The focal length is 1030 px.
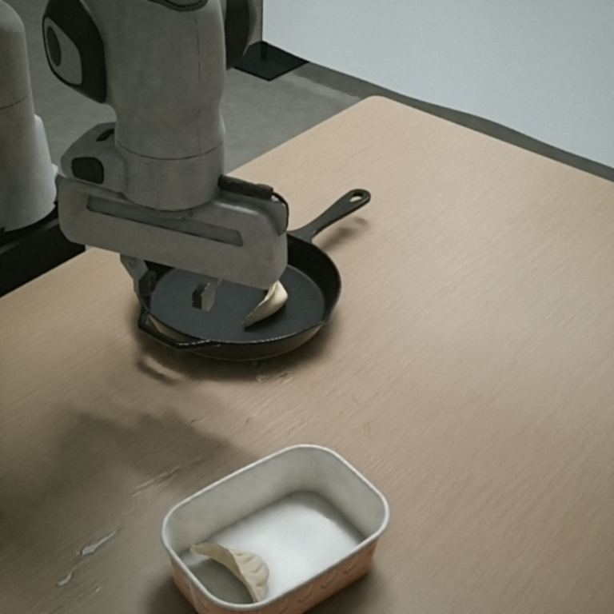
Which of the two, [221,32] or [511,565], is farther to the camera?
[511,565]

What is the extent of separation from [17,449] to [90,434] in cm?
6.4

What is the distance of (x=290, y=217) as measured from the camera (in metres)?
1.238

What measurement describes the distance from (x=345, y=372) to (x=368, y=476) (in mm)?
140

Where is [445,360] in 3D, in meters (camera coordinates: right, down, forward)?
(0.139, 0.054, 1.035)

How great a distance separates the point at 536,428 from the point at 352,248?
1.095ft

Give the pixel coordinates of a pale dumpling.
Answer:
[264,308]

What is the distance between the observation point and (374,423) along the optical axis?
956mm

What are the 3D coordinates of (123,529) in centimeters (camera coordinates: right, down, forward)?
(-14.9, 18.1, 83.8)

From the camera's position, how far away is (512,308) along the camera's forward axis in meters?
1.114

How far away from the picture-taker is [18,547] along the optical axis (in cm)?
81.8

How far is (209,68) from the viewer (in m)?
0.767

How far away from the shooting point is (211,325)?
1053 mm

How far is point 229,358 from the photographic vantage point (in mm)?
1011

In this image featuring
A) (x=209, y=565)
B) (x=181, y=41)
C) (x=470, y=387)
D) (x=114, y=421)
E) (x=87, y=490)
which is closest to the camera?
(x=181, y=41)

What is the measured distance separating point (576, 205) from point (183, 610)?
2.514 feet

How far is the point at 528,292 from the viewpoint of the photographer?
1.140m

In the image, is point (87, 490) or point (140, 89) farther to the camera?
point (87, 490)
